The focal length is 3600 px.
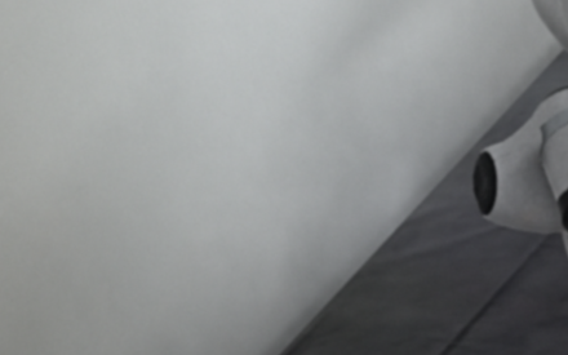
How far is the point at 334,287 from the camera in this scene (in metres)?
4.392

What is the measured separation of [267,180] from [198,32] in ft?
0.766

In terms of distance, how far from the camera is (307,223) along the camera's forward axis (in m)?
4.331

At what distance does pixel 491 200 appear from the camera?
3804 mm

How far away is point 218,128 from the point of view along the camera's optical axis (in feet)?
13.654

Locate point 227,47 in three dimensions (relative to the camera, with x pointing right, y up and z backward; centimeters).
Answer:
(-6.5, 15.1, -416.2)

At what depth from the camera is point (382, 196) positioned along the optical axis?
446.2cm

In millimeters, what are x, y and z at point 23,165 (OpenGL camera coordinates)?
(-280, 12, -3872)

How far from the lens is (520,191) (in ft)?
12.469

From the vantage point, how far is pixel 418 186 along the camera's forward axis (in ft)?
14.857

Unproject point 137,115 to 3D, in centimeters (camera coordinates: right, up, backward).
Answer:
(-16.4, 6.9, -403.1)

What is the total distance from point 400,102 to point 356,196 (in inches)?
5.67

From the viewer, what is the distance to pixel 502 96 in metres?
4.676

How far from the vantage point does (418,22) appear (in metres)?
4.494
